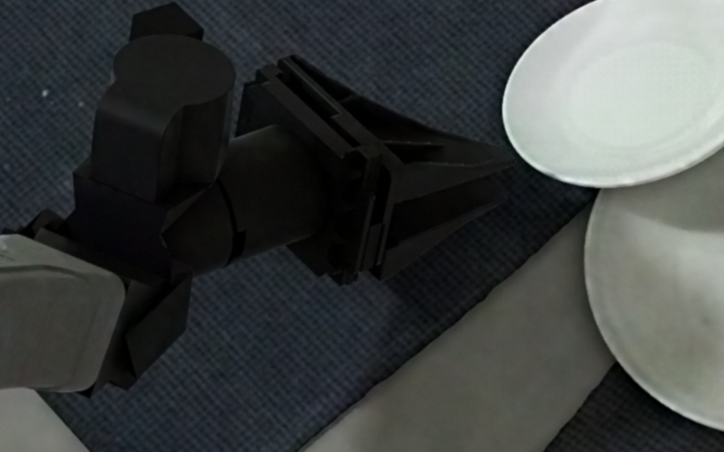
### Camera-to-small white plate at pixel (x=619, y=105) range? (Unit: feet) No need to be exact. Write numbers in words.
Six feet

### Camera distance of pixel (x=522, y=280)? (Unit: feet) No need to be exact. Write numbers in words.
Six feet

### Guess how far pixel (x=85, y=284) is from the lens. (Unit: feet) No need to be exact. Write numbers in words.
Five feet

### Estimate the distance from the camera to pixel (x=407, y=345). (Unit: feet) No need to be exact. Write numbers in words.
Six feet

